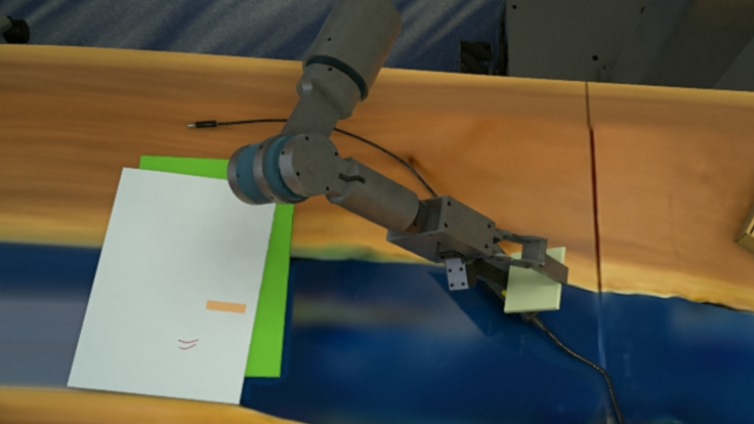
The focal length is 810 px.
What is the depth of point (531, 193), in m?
1.147
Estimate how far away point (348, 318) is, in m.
1.062
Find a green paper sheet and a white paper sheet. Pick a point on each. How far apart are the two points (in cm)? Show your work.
Green paper sheet: pixel (261, 362), depth ≈ 102.9 cm
White paper sheet: pixel (193, 346), depth ≈ 102.5 cm
Offset in the image plane ≈ 8.9 cm
Depth offset = 102.9 − 102.5 = 0.4 cm
Total distance = √(offset in the image plane² + depth offset²) = √(8.9² + 0.4²) = 8.9 cm
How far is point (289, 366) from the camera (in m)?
1.033
